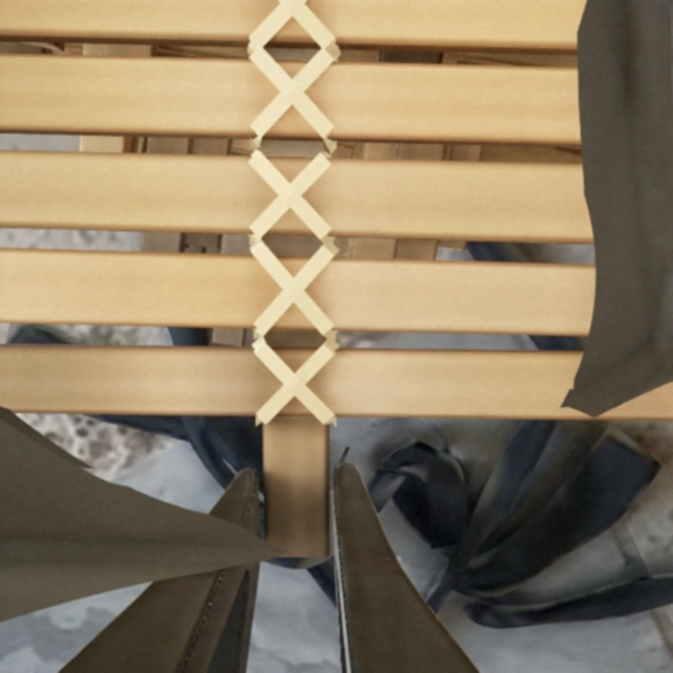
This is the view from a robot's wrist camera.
**Question:** Estimate the camera's range to the black cloth ties at pixel (628, 475).
(A) 21.8 cm
(B) 8.2 cm
(C) 13.4 cm
**Answer:** (A) 21.8 cm

**Question:** depth from camera for the spot at (402, 116)
(A) 19.0 cm
(B) 9.3 cm
**Answer:** (B) 9.3 cm

**Question:** how far away is the spot at (304, 279) from the camera in this shot
(A) 9.6 cm
(B) 5.0 cm
(C) 2.7 cm
(D) 18.3 cm
**Answer:** (A) 9.6 cm

